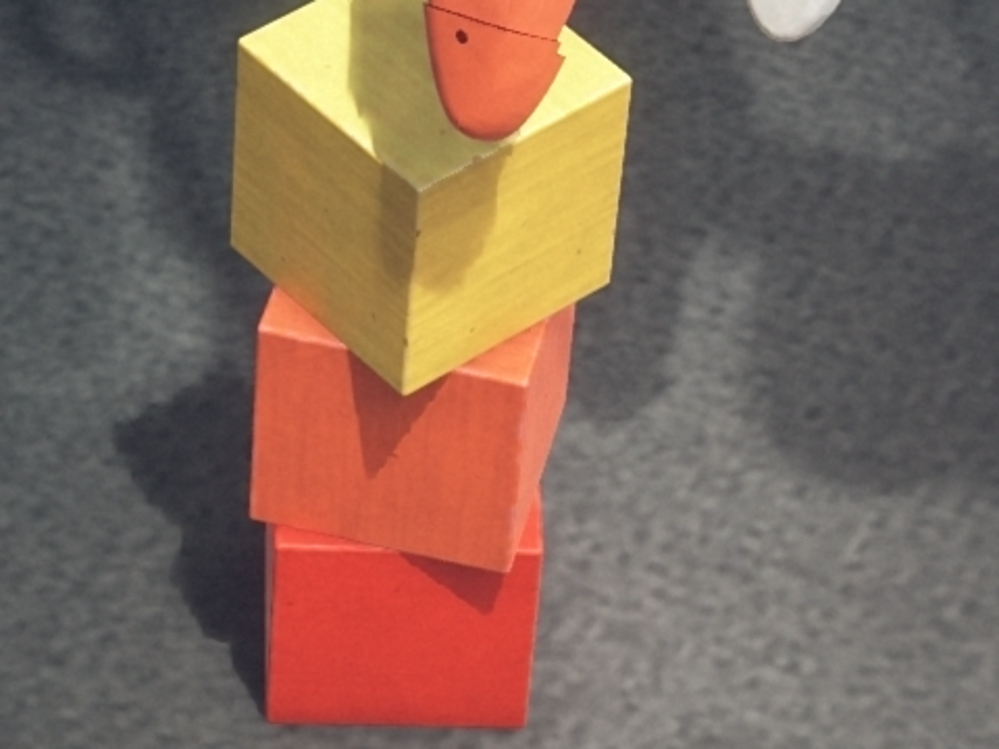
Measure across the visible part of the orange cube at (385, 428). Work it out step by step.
Physical size ≈ 3.5 cm
Opposite edges: (254, 421), (551, 439)
Apparent size = √((551 − 254)² + (439 − 421)²) = 298 px
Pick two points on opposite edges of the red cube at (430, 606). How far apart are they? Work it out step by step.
Physical size ≈ 3.0 cm
Opposite edges: (266, 606), (536, 606)
Apparent size = 536 − 266 = 270 px
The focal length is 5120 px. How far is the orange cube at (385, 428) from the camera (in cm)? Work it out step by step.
Depth = focal length × physical size ÷ apparent size = 5120 × 3.5 ÷ 298 = 60.1 cm
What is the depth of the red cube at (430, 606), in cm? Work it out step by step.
Depth = focal length × physical size ÷ apparent size = 5120 × 3.0 ÷ 270 = 56.9 cm
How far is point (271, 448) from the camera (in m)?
0.559
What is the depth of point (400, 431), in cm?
55.2
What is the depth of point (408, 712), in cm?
58.5
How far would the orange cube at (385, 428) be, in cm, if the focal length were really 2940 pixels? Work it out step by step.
Depth = focal length × physical size ÷ apparent size = 2940 × 3.5 ÷ 298 = 34.5 cm
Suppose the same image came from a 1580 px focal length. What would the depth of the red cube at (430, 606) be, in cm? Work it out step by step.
Depth = focal length × physical size ÷ apparent size = 1580 × 3.0 ÷ 270 = 17.6 cm
